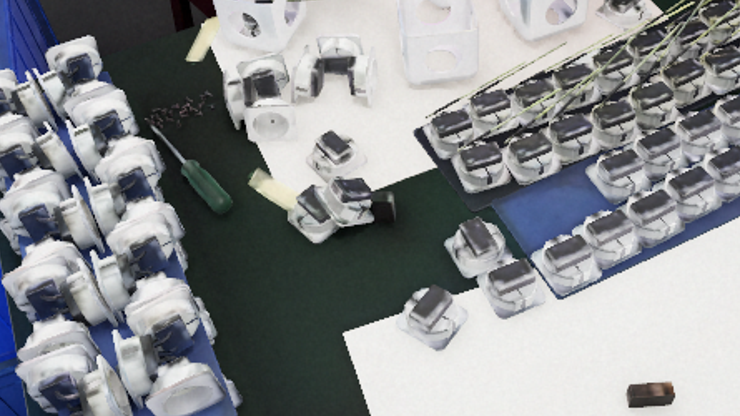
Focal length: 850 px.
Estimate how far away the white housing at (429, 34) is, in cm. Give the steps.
Physical size ≈ 8.2 cm
Edge pixels: (399, 38), (478, 28)
Apparent size = √((478 - 399)² + (38 - 28)²) = 80 px
Depth = focal length × physical size / apparent size = 850 × 8.2 / 80 = 87.1 cm
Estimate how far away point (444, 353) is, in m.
0.727
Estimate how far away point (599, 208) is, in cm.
80.8
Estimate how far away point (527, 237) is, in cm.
79.3
